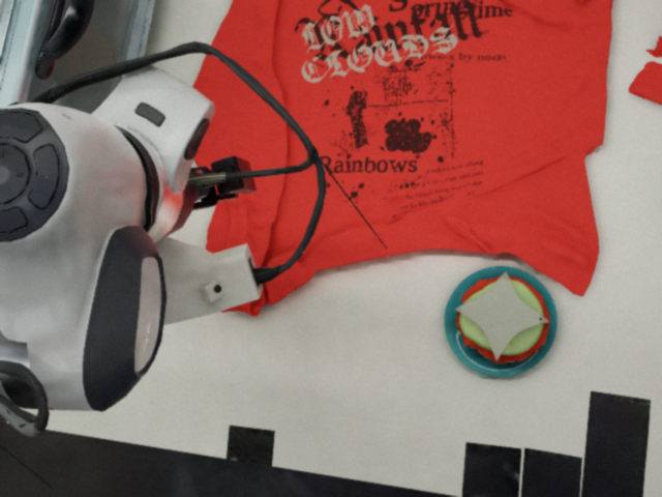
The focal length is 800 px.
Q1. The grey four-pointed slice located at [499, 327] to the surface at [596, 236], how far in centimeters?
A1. 12.3 centimetres

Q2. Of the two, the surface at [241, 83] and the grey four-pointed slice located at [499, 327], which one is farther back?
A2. The surface at [241, 83]

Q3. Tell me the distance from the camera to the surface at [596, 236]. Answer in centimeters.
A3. 72.3 centimetres

